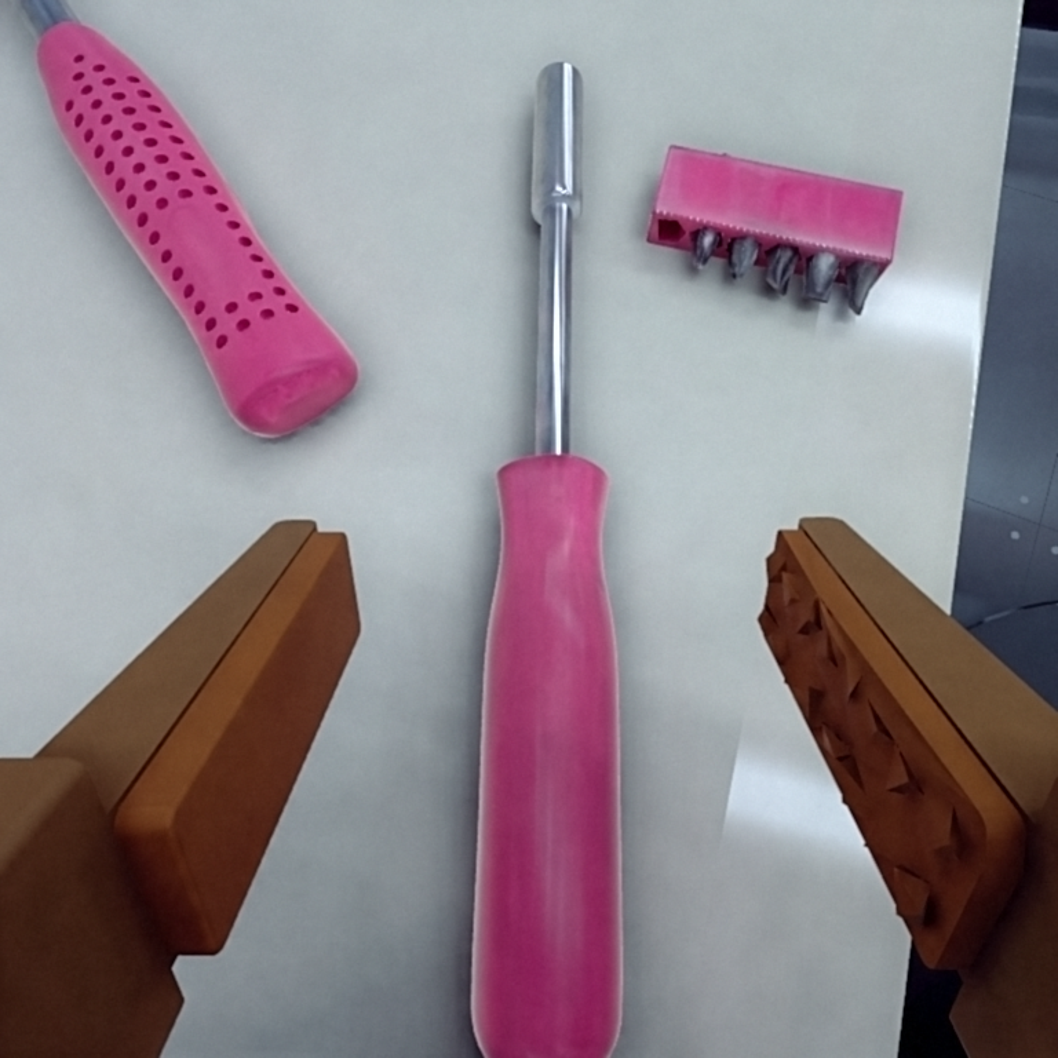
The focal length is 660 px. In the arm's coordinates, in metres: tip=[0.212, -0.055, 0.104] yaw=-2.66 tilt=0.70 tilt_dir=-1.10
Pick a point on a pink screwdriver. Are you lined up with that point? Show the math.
Pink screwdriver: at (547, 631)
Spot straight below the gripper: (552, 614)
Offset right in the image ≈ -0.001 m
Offset up in the image ≈ -0.003 m
Image right, in the arm's axes = (cos(yaw), sin(yaw)) = (cos(-2.66), sin(-2.66)) = (-0.886, -0.463)
Image up, in the arm's axes = (-sin(yaw), cos(yaw)) = (0.463, -0.886)
Move = offset right * image right + offset up * image up = -0.001 * (-0.886, -0.463) + (-0.003) * (0.463, -0.886) = (-0.001, 0.003) m
Target = tip + move = (0.212, -0.055) + (-0.001, 0.003) = (0.211, -0.052) m
Length of the move = sqrt((-0.001)^2 + 0.003^2) = 0.003 m
Lined up (within 0.02 m)? 0.003 < 0.02, so yes
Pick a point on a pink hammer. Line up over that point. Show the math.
Pink hammer: at (139, 127)
Spot straight below the gripper: (552, 614)
Offset right in the image ≈ -0.079 m
Offset up in the image ≈ 0.095 m
Image right, in the arm's axes = (cos(yaw), sin(yaw)) = (cos(-2.66), sin(-2.66)) = (-0.886, -0.463)
Image up, in the arm's axes = (-sin(yaw), cos(yaw)) = (0.463, -0.886)
Move = offset right * image right + offset up * image up = -0.079 * (-0.886, -0.463) + 0.095 * (0.463, -0.886) = (0.114, -0.048) m
Target = tip + move = (0.212, -0.055) + (0.114, -0.048) = (0.326, -0.103) m
Length of the move = sqrt(0.114^2 + (-0.048)^2) = 0.124 m
Lined up already (within 0.02 m)? 0.124 >= 0.02, so no
